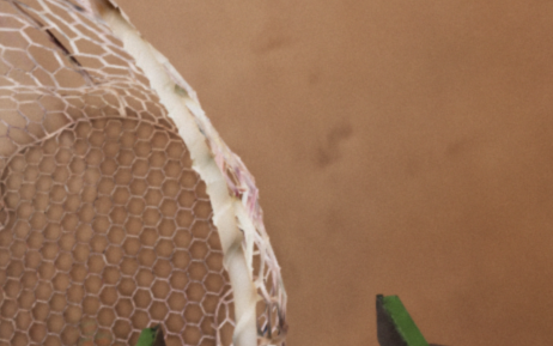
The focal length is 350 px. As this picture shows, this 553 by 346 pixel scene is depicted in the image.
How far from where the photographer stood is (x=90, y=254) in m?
0.53

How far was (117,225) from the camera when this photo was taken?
21.11 inches

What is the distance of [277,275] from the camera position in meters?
0.29

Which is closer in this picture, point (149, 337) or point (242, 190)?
point (149, 337)

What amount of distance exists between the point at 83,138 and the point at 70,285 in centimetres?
23.5

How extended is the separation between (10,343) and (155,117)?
1.348 ft

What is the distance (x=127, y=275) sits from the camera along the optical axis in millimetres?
522

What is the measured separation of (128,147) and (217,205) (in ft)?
1.54

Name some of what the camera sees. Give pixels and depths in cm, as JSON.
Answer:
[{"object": "mesh basket", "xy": [196, 129], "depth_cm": 14.8}]

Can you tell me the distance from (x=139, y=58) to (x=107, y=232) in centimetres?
45.9

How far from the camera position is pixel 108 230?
0.54m

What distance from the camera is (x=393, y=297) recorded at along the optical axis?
0.14 meters

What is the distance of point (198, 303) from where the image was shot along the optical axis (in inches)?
20.11

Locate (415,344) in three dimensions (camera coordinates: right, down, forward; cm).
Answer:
(4.4, 5.5, 11.5)

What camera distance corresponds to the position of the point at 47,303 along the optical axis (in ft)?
1.71

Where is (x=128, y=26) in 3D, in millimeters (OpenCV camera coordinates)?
(-67, -65, 154)

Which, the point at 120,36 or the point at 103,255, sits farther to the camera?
the point at 103,255

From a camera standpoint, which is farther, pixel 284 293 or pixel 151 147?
pixel 151 147
